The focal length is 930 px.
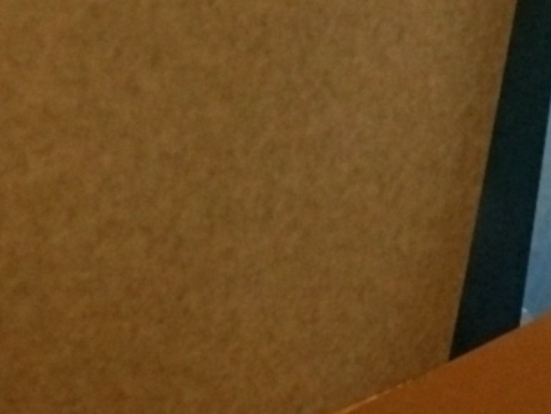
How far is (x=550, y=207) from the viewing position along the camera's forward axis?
628mm

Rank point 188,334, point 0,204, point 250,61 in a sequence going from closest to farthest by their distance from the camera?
point 0,204, point 250,61, point 188,334

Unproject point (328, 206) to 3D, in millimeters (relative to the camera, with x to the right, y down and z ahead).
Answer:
(24, 0, 418)

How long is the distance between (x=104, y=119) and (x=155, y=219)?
0.164ft

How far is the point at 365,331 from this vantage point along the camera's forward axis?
1.546 ft

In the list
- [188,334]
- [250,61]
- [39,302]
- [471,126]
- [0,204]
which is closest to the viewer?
[0,204]

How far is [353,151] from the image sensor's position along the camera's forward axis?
0.416 meters

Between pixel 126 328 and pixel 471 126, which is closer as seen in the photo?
pixel 126 328

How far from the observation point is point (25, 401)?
1.135 feet

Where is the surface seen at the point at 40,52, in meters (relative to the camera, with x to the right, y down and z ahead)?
(-0.076, -0.050, 0.298)

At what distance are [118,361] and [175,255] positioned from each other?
48 millimetres

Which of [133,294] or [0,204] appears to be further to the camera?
[133,294]

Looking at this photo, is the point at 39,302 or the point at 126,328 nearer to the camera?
the point at 39,302

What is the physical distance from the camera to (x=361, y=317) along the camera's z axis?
46.4 centimetres

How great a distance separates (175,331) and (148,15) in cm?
13.4

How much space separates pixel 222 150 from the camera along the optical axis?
364 millimetres

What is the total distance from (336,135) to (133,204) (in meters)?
0.103

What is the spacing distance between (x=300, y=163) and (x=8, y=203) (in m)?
0.134

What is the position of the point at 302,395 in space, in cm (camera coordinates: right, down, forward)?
(1.3, 9.1, 45.6)

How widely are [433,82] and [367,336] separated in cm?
13.1

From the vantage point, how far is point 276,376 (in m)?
0.438

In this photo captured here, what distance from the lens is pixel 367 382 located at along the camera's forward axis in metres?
0.488

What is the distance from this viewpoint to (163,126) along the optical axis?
1.120 ft
